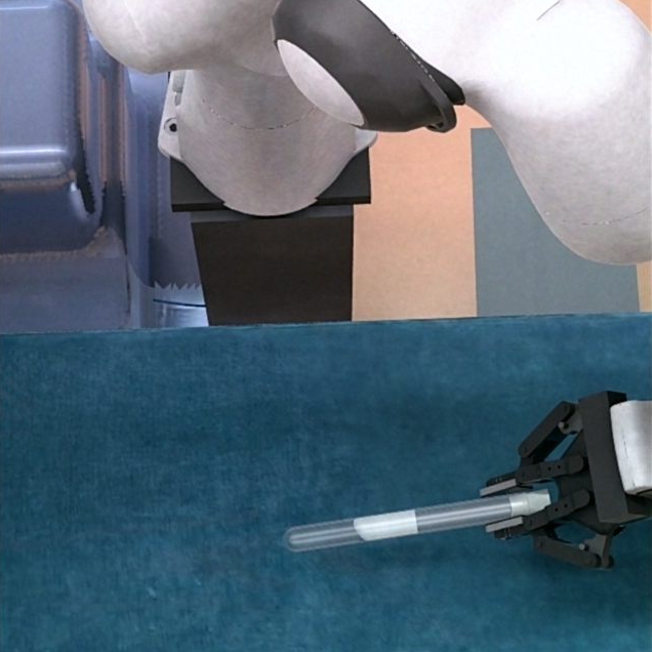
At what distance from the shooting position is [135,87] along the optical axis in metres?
2.20

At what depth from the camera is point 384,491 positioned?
1.72 m

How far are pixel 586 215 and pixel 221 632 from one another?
61.3 cm

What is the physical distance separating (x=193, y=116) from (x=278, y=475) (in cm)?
30.1

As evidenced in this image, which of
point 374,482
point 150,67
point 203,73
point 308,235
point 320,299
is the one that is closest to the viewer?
point 150,67

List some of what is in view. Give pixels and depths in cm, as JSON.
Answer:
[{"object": "clear tube", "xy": [348, 530], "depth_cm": 163.4}]

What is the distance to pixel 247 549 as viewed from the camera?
5.581 ft

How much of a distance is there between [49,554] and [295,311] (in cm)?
42.3

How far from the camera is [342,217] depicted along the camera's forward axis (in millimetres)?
1801

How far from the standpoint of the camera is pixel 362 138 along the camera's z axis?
5.892 ft

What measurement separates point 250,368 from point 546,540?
0.31 metres

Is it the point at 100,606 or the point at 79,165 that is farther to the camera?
the point at 79,165

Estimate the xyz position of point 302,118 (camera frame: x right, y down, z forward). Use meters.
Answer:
(-0.018, -0.164, 1.663)

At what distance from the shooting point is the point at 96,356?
1.76 m

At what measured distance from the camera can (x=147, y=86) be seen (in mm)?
2204

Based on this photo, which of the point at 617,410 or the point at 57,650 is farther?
the point at 57,650

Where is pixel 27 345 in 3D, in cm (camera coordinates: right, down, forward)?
(-25.0, 1.7, 176.0)

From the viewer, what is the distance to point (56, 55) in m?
1.82
